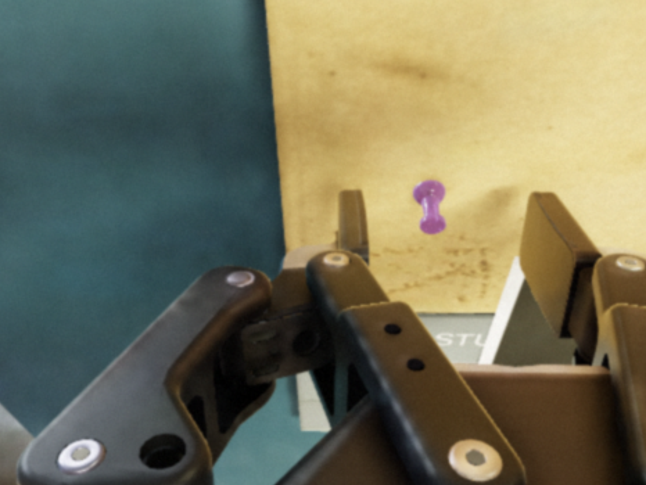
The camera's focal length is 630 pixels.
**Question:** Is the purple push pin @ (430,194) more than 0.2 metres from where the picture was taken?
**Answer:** no

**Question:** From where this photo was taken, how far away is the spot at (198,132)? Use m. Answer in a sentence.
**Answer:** The spot at (198,132) has a depth from the camera of 0.182 metres.

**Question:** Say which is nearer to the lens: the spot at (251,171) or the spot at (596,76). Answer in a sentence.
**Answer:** When the spot at (251,171) and the spot at (596,76) are compared by distance to the camera, the closer is the spot at (596,76).

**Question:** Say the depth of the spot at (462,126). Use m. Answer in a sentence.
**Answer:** From the look of it, the spot at (462,126) is 0.161 metres from the camera.

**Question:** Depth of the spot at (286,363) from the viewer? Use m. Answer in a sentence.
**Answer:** Seen from the camera, the spot at (286,363) lies at a depth of 0.123 metres.

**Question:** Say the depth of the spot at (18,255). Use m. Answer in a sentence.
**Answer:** From where the picture was taken, the spot at (18,255) is about 0.227 metres away.

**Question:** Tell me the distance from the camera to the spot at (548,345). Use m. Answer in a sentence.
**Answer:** The range from the camera to the spot at (548,345) is 0.246 metres.

